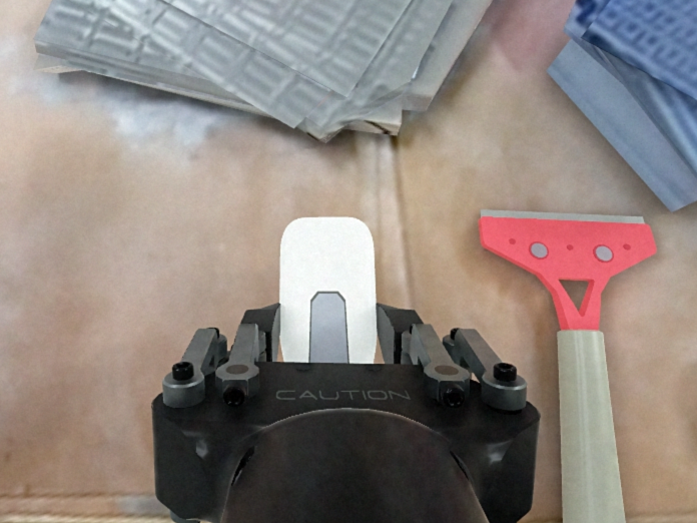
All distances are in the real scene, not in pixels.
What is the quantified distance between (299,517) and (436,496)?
0.067 feet

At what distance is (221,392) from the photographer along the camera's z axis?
120 millimetres

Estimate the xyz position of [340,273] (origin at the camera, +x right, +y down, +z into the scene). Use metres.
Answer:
(-0.005, 0.005, 0.229)

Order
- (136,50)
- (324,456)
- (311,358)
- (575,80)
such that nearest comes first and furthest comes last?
(324,456)
(311,358)
(136,50)
(575,80)

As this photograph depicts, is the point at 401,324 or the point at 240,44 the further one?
the point at 240,44

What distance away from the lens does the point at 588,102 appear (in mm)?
330

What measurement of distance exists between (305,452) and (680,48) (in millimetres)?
287

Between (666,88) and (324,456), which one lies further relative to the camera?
(666,88)

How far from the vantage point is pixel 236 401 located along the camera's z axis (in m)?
0.117

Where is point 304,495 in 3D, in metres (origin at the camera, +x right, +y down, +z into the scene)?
(-0.007, 0.033, 0.072)

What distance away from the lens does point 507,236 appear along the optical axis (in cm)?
30.7

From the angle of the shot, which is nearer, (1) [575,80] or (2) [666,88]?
(2) [666,88]

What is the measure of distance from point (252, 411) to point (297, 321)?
10.7cm

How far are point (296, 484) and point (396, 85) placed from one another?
26.5cm

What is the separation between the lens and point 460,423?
4.59 inches

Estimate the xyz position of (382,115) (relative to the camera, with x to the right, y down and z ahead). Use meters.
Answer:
(0.019, -0.088, 0.302)

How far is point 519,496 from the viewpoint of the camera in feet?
0.394

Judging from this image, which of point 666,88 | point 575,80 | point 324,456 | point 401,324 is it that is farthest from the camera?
point 575,80

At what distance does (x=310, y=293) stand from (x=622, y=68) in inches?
7.79

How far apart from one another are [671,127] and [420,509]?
10.36 inches

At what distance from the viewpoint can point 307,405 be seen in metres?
0.120

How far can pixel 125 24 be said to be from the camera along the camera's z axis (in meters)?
0.294

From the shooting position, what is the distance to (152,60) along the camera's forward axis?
0.290 meters
